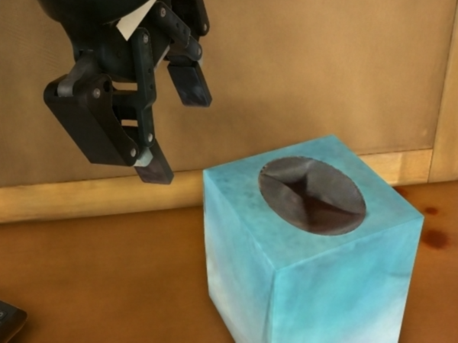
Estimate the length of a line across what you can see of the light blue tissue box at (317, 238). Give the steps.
Physical size ~ 15.6 cm
Opposite edges: (204, 238), (419, 238)
Apparent size = 419 - 204 = 215 px
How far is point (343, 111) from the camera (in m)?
0.568
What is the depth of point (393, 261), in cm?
39.8
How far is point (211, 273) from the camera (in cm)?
46.9
